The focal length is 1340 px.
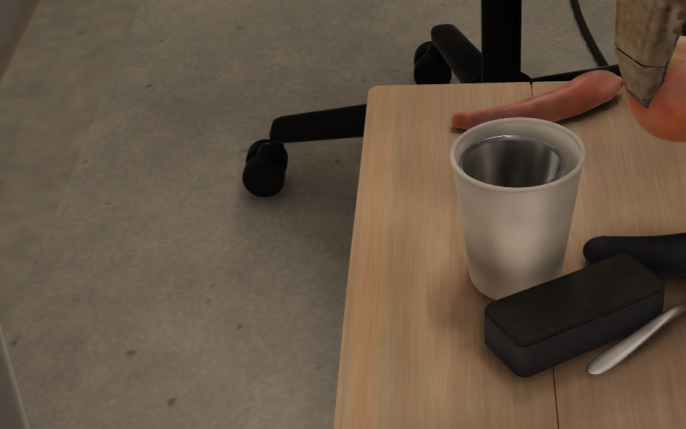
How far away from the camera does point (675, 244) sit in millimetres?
947

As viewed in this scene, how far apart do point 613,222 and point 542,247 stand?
13.1cm

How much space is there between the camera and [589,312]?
2.929 ft

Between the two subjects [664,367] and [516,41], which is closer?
[664,367]

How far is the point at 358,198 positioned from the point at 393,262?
0.303ft

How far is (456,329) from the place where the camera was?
0.938 meters

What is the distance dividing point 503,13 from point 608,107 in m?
0.560

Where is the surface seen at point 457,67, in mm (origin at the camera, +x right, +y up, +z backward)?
(165, 213, -1935)

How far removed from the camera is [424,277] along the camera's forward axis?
0.989 metres

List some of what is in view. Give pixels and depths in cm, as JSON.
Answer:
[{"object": "dark whiteboard eraser", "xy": [616, 296], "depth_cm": 90.5}, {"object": "metal utensil", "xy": [606, 358], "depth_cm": 89.7}]

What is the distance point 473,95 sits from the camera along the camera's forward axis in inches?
47.46

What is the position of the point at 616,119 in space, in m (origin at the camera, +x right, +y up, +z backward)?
(0.236, 0.082, -1.156)

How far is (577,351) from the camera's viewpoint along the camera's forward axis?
901 millimetres

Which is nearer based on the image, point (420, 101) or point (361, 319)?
point (361, 319)

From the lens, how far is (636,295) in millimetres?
905

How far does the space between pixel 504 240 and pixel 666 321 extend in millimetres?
123

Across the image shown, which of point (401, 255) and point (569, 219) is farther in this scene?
point (401, 255)

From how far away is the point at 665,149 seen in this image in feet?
3.645
